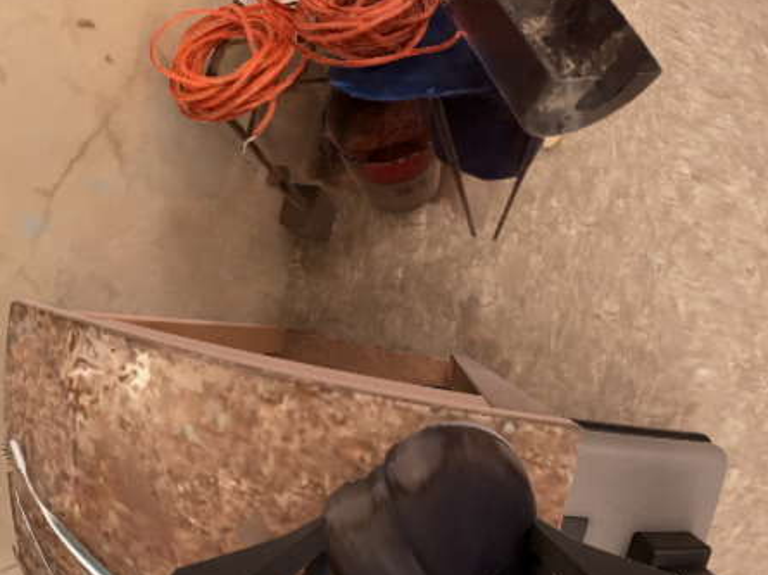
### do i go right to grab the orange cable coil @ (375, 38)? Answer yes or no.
no

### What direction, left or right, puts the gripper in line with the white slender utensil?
Going by the photo, left.

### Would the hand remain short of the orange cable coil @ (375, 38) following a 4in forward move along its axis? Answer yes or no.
yes

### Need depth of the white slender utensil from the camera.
It's 6.6in away.

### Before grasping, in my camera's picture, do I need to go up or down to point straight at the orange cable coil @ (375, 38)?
I'd say up.

